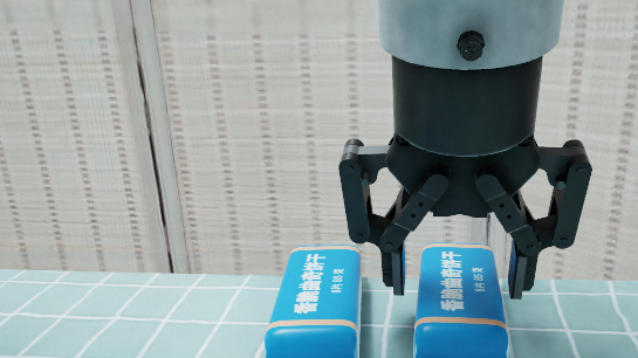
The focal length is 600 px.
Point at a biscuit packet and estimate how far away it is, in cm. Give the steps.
Location: (447, 301)
Edge pixels: (415, 312), (504, 312)
Size in pixels = 504 - 415 = 89 px
True size ≈ 5.1 cm
Depth = focal length * true size / size in pixels = 600 * 5.1 / 89 = 34.4 cm
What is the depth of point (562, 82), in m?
0.73
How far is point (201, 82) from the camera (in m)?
0.83
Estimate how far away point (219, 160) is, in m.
0.87
